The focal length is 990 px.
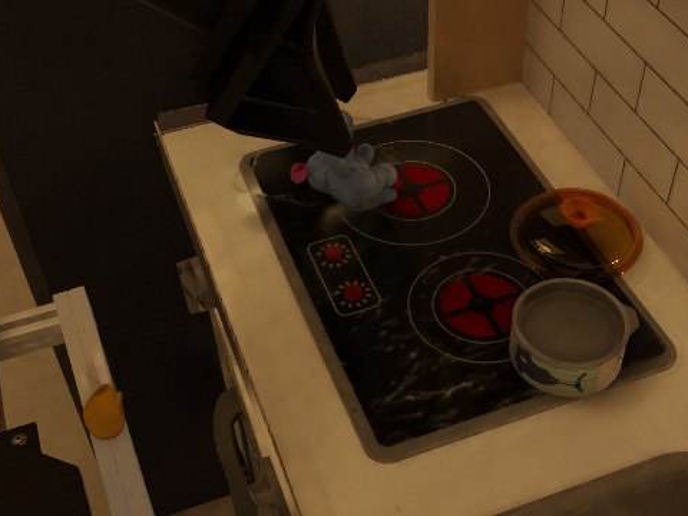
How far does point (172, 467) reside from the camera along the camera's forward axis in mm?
1223

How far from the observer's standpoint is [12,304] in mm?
1556

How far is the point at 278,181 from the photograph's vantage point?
0.694m

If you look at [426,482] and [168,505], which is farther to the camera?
[168,505]

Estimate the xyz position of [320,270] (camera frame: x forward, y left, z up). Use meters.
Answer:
(0.633, 0.015, -0.008)

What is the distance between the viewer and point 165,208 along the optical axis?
3.203 ft

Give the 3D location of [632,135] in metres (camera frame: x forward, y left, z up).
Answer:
(0.632, -0.185, 0.078)

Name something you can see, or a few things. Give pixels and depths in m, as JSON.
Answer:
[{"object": "amber glass lid", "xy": [559, 230], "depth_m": 0.624}, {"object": "round grey container", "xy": [579, 349], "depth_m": 0.553}, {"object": "blue animal toy", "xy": [351, 172], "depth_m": 0.652}]

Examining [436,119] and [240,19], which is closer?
[240,19]

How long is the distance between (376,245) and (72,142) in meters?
0.378

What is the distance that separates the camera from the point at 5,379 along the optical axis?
1.454 meters

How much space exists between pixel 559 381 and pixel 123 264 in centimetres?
57.2

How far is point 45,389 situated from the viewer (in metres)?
1.438

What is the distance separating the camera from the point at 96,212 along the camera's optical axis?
3.125ft

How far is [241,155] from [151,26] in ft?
0.661

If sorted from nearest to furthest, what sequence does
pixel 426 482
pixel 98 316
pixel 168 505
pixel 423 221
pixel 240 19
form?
pixel 240 19
pixel 426 482
pixel 423 221
pixel 98 316
pixel 168 505

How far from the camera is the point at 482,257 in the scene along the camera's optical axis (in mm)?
634

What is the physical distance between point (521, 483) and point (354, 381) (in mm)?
110
